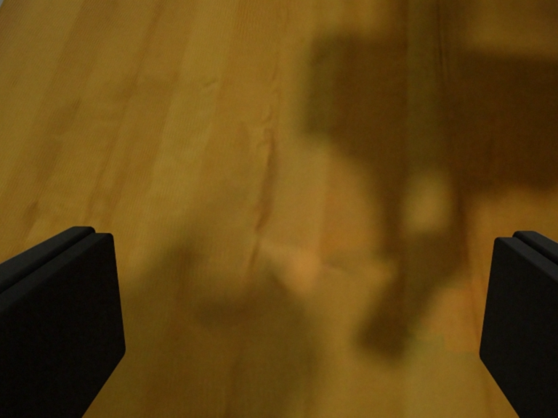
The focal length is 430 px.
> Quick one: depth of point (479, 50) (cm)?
29.8
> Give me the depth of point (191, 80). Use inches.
14.8
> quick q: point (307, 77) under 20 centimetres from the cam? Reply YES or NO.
NO
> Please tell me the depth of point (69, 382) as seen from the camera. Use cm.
5.8
